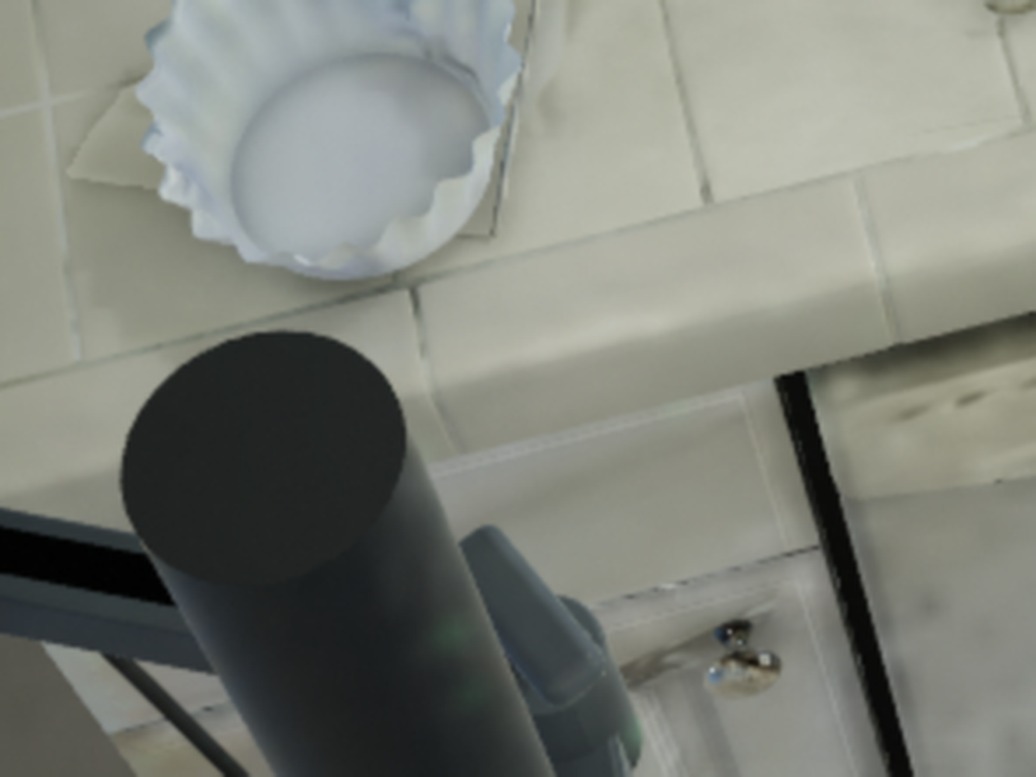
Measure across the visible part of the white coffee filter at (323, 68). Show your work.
True size ≈ 13.1 cm
Edge pixels: (143, 36), (521, 105)
Size in the image = sqrt((521 - 143)^2 + (105 - 36)^2) = 384 px
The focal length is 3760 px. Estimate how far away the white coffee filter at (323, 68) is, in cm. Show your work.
Distance from the camera = focal length * true size / size in the image = 3760 * 13.1 / 384 = 128.3 cm
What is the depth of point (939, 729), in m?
1.582
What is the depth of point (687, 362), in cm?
128.7
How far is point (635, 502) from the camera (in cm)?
137.5
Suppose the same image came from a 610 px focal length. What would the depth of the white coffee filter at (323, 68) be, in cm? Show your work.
Distance from the camera = focal length * true size / size in the image = 610 * 13.1 / 384 = 20.8 cm
